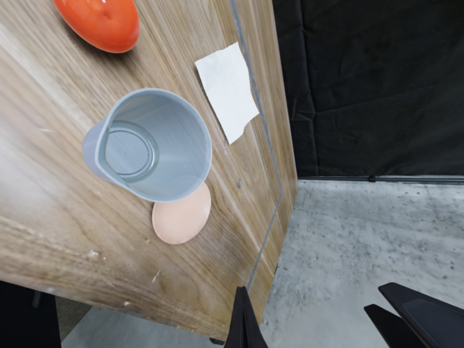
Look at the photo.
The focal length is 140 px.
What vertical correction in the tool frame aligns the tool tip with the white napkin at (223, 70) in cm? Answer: up: 26.3 centimetres
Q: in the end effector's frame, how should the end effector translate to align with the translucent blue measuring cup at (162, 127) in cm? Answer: left: 7.8 centimetres; up: 12.5 centimetres
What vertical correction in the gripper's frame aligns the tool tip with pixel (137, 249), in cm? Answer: down: 1.6 centimetres
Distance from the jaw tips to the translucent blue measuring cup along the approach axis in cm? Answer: approximately 5.9 centimetres
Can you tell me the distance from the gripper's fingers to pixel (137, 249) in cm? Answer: approximately 14.5 centimetres
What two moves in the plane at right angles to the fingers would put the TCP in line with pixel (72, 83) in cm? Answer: left: 14.5 centimetres; up: 15.7 centimetres
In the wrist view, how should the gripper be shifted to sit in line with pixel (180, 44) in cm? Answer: left: 8.0 centimetres; up: 25.9 centimetres
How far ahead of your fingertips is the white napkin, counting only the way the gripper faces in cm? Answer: approximately 18.3 centimetres
